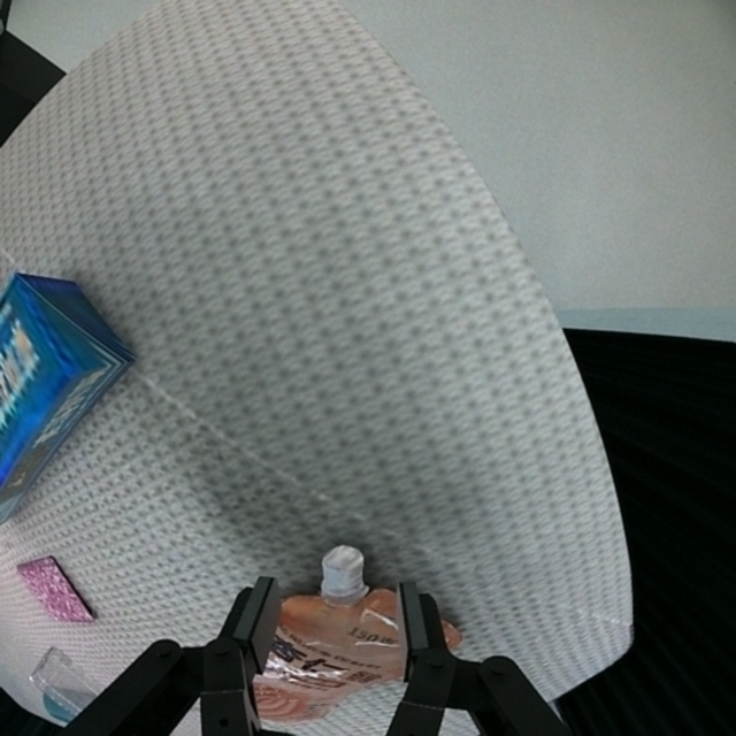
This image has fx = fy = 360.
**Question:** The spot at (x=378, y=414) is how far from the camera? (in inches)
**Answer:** Approx. 6.0 inches.

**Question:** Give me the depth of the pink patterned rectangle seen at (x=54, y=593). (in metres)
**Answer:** Approx. 0.170 metres.

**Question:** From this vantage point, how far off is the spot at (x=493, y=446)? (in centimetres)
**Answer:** Approx. 15.4 centimetres.

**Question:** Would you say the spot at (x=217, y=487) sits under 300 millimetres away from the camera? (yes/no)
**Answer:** Yes.

